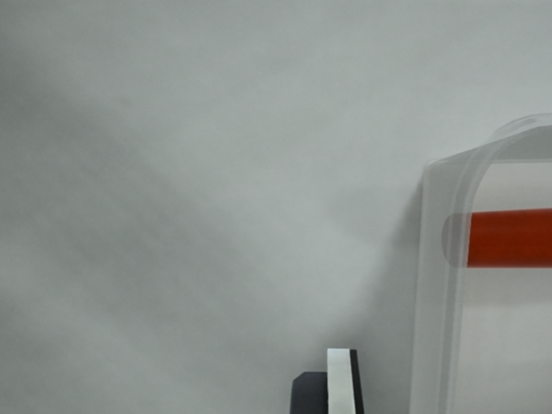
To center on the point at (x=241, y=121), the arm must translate left.
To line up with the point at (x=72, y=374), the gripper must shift left.
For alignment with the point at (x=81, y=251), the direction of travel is left.
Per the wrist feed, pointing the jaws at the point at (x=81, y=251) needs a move up.
